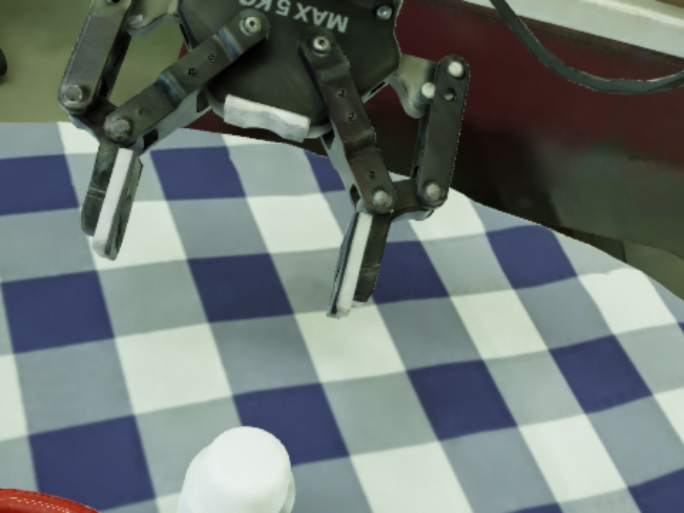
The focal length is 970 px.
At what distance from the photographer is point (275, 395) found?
441 millimetres

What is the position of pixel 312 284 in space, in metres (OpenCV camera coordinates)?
(-0.015, 0.014, 0.491)

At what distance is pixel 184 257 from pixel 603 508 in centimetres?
23.3

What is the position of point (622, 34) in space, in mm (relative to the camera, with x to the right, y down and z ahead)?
(228, -181, 782)

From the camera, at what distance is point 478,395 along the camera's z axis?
1.539 ft

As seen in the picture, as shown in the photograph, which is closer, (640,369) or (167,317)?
(167,317)

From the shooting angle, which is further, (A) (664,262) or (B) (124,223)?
(A) (664,262)

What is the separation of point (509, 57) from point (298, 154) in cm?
31.5

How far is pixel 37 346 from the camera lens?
42.8 cm

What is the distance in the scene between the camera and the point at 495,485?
43.7cm

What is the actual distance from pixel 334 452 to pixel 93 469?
4.04 inches

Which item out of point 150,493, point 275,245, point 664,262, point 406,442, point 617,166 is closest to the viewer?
point 150,493

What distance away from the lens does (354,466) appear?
0.426 metres

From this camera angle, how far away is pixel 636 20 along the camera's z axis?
2.531 ft

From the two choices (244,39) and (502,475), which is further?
(502,475)

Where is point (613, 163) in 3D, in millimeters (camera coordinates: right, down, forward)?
(247, -85, 875)

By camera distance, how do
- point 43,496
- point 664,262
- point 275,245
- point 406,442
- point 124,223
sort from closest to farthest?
point 43,496 < point 124,223 < point 406,442 < point 275,245 < point 664,262

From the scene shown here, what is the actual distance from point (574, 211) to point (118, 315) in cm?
57.8

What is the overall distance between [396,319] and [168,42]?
1440 mm

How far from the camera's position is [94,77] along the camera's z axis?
339mm

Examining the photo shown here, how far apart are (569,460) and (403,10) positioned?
0.437 m

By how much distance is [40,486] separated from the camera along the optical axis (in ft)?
1.264

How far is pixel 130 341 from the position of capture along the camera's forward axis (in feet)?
1.449
